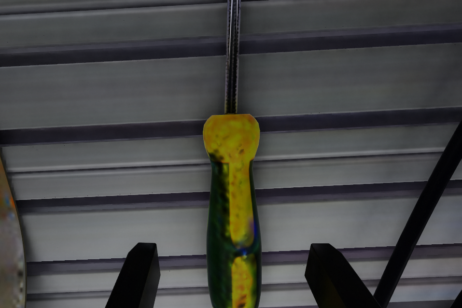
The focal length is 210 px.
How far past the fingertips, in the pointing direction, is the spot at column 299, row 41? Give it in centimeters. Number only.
6

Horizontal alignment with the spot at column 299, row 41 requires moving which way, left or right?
right

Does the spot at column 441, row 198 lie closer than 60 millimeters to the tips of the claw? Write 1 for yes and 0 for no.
0

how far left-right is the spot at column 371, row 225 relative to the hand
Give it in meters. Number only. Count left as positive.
-0.08

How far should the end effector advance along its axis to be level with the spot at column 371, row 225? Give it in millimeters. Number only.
37

